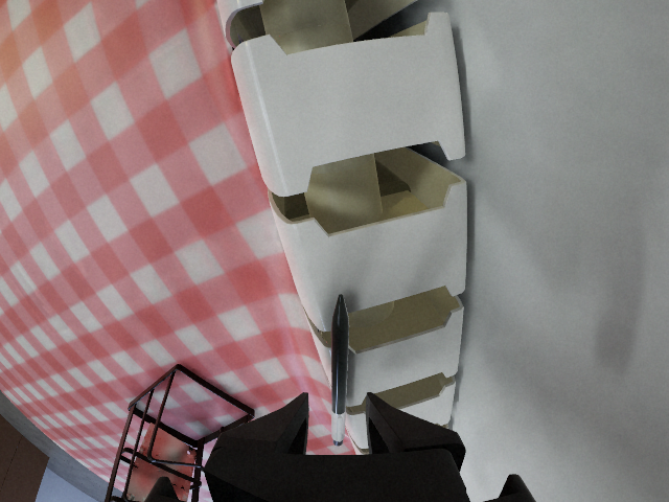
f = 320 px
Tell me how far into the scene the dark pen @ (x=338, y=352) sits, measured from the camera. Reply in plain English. Measured from the camera, the dark pen @ (x=338, y=352) is 5.7 inches away.
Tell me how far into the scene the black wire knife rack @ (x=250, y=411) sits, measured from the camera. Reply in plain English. Measured from the camera, the black wire knife rack @ (x=250, y=411) is 13.7 inches away.
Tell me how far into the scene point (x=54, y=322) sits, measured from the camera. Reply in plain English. Measured from the camera, point (x=54, y=322) is 10.2 inches away.
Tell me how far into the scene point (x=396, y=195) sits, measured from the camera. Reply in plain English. Measured from the camera, point (x=396, y=195) is 7.8 inches away.
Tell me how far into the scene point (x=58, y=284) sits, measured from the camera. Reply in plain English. Measured from the camera, point (x=58, y=284) is 9.4 inches away.
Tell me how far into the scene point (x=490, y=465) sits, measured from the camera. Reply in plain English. Measured from the camera, point (x=490, y=465) is 6.4 inches away.
